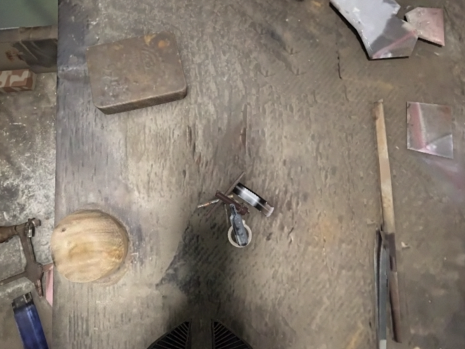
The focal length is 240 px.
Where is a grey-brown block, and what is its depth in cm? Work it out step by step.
Pixel: (112, 88)
Opposite edges: (90, 82), (181, 64)
Size in pixels = √((181 − 90)² + (82 − 64)²) = 93 px
Physical size ≈ 8.5 cm
Depth = focal length × physical size / size in pixels = 240 × 8.5 / 93 = 21.9 cm
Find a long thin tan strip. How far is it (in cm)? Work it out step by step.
Pixel: (382, 154)
Opposite edges: (377, 100), (397, 342)
Size in pixels = √((397 − 377)² + (342 − 100)²) = 243 px
Physical size ≈ 21.7 cm
Depth = focal length × physical size / size in pixels = 240 × 21.7 / 243 = 21.4 cm
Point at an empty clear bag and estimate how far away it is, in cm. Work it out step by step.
Pixel: (434, 137)
Opposite edges: (430, 103), (430, 153)
Size in pixels = 153 − 103 = 50 px
Physical size ≈ 4.9 cm
Depth = focal length × physical size / size in pixels = 240 × 4.9 / 50 = 23.5 cm
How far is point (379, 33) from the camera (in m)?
0.236
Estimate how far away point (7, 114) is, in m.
0.352
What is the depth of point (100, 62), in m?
0.224
